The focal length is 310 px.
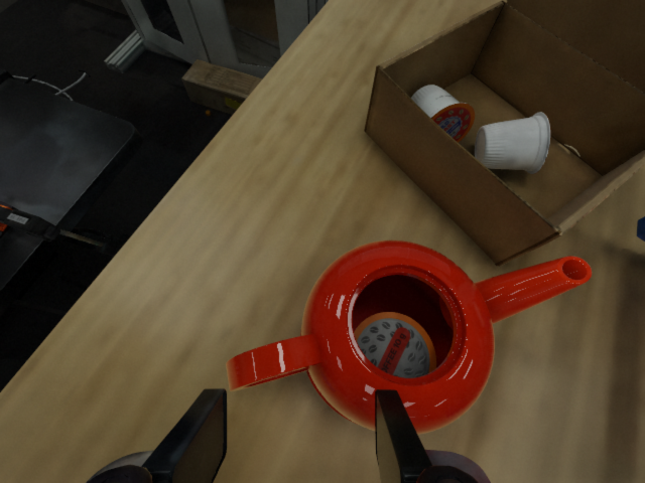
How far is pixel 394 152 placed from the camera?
27.9 centimetres

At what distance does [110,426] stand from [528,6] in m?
0.448

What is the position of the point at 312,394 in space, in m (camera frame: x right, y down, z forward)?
(-0.007, 0.105, 0.212)

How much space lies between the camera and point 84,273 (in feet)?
3.560

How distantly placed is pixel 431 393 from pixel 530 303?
7.3 centimetres

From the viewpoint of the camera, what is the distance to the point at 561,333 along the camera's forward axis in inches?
9.02

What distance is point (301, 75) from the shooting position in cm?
33.6

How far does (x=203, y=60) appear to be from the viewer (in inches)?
53.36

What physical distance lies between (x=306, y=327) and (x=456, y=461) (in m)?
0.098

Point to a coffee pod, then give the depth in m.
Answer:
[506, 144], 0.251 m

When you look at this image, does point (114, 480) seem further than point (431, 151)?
No

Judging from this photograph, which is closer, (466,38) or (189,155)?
(466,38)

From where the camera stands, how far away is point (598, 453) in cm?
19.9

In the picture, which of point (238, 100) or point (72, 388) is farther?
point (238, 100)

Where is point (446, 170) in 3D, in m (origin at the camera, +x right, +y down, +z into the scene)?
(0.093, -0.053, 0.234)

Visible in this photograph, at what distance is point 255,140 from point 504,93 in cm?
25.4

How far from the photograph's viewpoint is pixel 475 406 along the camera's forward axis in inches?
8.26

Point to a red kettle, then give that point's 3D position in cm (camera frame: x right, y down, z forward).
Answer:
(381, 267), at (3.0, 1.3, 16.0)

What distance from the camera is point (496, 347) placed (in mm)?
225
